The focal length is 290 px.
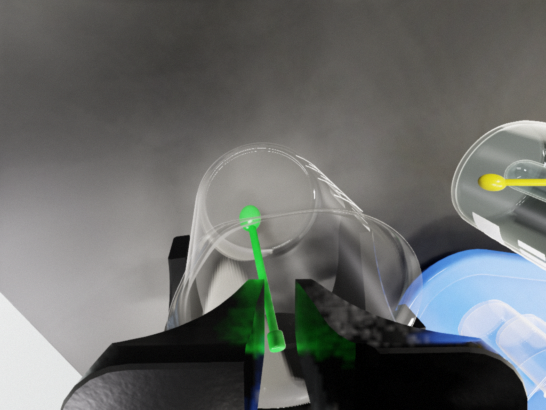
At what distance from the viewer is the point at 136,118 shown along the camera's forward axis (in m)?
0.141

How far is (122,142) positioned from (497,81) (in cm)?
21.1

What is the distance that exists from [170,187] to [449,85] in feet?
0.547

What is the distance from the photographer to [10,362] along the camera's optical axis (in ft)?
3.584

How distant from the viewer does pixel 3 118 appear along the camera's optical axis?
0.428 feet

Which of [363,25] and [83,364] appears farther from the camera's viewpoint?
[83,364]

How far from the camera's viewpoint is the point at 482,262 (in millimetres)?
190

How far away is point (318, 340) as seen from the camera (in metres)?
0.072

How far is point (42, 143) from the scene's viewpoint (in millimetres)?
138

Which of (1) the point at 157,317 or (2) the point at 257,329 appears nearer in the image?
(2) the point at 257,329

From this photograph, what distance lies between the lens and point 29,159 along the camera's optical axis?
0.139m

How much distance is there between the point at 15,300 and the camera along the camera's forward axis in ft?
0.556

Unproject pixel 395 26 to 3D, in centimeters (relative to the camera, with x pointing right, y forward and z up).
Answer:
(6.2, 14.5, 8.9)

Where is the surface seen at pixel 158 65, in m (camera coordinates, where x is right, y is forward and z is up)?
(-0.053, 0.133, 0.064)

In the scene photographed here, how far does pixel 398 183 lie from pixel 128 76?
16.2 cm

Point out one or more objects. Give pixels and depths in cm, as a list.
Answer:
- green stirrer (275, 334): 11.6 cm

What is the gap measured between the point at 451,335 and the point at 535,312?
318 millimetres

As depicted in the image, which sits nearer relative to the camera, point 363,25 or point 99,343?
point 363,25
